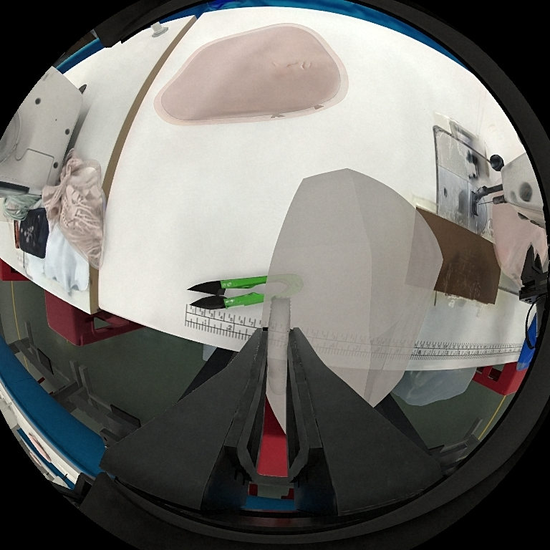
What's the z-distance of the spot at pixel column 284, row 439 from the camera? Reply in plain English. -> Relative to the camera, the spot at pixel column 284, row 439 sits at a depth of 53.7 cm.
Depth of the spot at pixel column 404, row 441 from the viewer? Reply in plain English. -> Relative to the camera, the spot at pixel column 404, row 441 sits at a depth of 2.6 cm.
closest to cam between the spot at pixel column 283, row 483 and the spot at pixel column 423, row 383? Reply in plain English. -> Of the spot at pixel column 283, row 483 and the spot at pixel column 423, row 383, nearest the camera position is the spot at pixel column 423, row 383.
